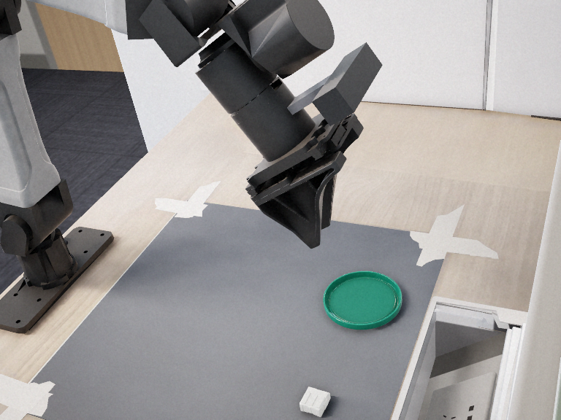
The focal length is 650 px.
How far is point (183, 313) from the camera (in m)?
0.80
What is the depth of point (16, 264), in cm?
222.7
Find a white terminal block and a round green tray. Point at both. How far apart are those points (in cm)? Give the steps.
White terminal block: at (318, 405), depth ~ 64.1 cm
Round green tray: at (344, 296), depth ~ 77.4 cm
Gap across the image ~ 9.7 cm
Depth gap = 77.4 - 64.1 = 13.3 cm
Total distance = sqrt(gap across the image**2 + depth gap**2) = sqrt(9.7**2 + 13.3**2) = 16.5 cm
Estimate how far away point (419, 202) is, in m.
0.91
